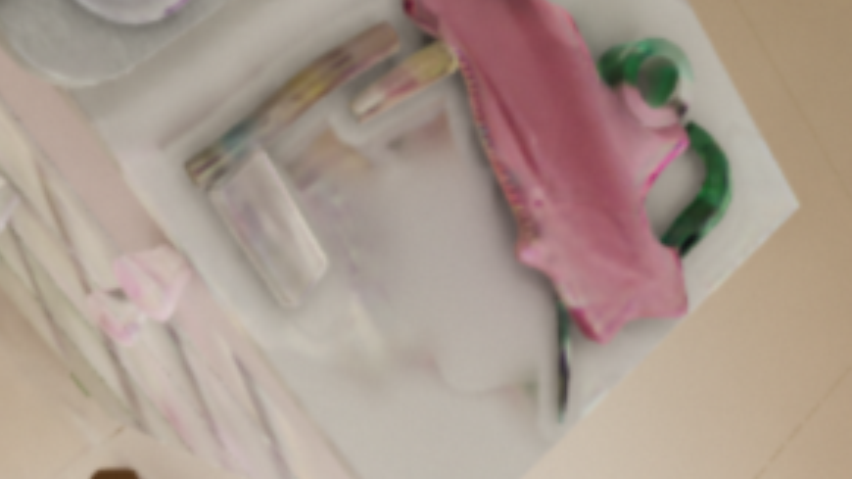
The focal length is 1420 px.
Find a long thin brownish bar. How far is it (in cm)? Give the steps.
Position in the image: (359, 51)
Edges: (188, 177), (393, 28)
Size in pixels = sqrt((393 - 188)^2 + (177 - 28)^2) = 253 px
Actual size ≈ 13.1 cm
Distance from the camera = focal length * actual size / size in pixels = 1420 * 13.1 / 253 = 73.5 cm
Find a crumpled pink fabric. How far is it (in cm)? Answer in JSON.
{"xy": [586, 145], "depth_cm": 78.0}
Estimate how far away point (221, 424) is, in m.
0.936
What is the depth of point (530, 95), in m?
0.758
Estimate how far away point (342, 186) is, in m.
0.729
